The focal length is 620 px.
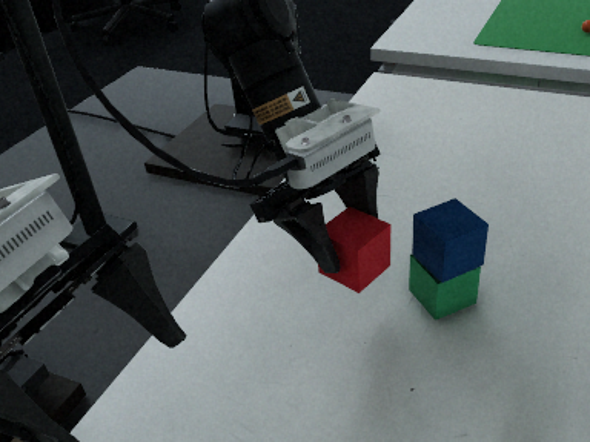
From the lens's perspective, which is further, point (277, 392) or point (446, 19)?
point (446, 19)

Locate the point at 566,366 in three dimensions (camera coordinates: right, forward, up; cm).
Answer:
(24.5, 54.7, -13.1)

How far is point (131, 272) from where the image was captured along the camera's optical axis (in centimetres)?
40.7

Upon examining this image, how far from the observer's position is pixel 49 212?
325 millimetres

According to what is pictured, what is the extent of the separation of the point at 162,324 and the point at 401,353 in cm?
25.1

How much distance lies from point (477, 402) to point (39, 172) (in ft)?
2.49

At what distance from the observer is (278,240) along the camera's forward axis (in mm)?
732

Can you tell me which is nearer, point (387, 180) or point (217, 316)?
point (217, 316)

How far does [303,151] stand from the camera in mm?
459

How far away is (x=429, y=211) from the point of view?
0.58 metres

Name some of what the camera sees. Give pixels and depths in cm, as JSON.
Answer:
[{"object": "red cube", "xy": [372, 235], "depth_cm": 55.4}, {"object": "blue cube", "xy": [463, 247], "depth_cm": 56.2}, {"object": "green cube", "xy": [420, 287], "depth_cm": 61.5}]

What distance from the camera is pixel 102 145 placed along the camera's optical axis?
104.1cm

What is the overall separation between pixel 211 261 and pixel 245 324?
0.17m

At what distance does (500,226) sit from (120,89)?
80.6 centimetres

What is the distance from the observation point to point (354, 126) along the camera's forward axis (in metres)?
0.48

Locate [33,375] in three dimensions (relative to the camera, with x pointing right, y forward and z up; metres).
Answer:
(-0.241, 0.585, -0.143)

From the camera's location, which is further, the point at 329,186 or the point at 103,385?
the point at 103,385

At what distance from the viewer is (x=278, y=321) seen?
62.6 cm
